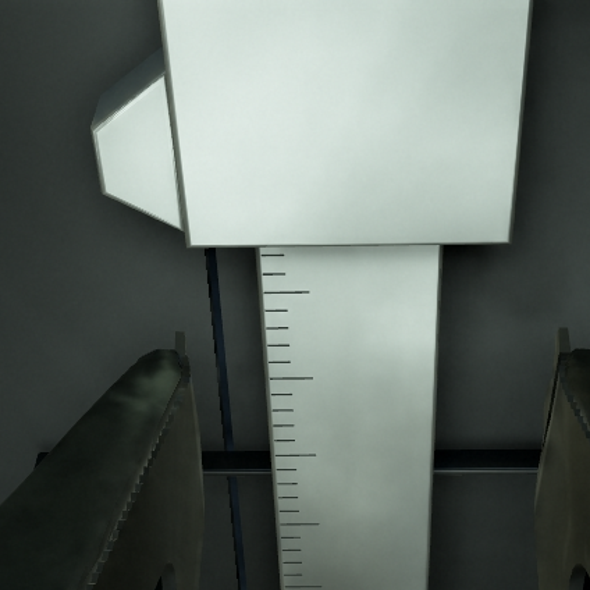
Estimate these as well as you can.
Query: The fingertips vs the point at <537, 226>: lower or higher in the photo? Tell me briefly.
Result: The fingertips are lower in the photo.
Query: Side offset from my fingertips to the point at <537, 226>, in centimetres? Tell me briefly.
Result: Something like 1.5 cm to the right.
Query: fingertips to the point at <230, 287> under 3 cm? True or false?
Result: true
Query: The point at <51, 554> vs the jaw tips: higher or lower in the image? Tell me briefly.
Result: In the image, the point at <51, 554> appears lower than the jaw tips.
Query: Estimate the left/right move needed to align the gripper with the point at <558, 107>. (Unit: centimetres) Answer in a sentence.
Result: I'd say 1.6 cm to the right.
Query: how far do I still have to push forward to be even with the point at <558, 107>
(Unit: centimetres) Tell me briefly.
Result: 1.1 cm in the pointing direction.
